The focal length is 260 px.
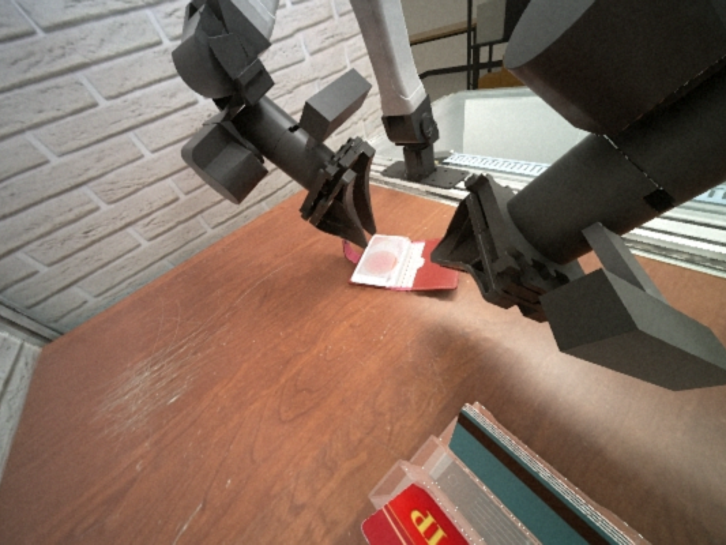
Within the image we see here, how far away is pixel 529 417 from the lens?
0.22m

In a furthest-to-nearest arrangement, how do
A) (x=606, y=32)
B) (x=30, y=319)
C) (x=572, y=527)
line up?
(x=30, y=319) > (x=572, y=527) > (x=606, y=32)

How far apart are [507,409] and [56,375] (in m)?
0.64

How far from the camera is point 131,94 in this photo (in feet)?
1.51

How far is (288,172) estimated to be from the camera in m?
0.31

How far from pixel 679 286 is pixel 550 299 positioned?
0.28 metres

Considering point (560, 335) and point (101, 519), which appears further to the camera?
point (101, 519)

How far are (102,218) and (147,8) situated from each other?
1.229 feet

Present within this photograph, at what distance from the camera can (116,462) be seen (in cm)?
28.3

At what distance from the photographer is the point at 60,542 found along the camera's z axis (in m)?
0.24

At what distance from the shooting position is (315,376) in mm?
294

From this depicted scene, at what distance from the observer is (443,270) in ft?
1.11

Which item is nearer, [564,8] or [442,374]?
[564,8]

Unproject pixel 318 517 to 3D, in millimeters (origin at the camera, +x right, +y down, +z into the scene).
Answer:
(-36, 195, 207)

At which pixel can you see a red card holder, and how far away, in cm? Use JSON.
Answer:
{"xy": [376, 255], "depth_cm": 38.9}

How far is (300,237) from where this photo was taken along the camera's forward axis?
51.6 cm

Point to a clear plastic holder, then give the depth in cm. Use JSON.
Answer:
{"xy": [482, 510], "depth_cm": 15.3}

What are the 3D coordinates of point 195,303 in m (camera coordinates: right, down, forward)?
(-0.294, 0.053, 0.452)

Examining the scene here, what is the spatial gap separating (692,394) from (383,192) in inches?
19.48
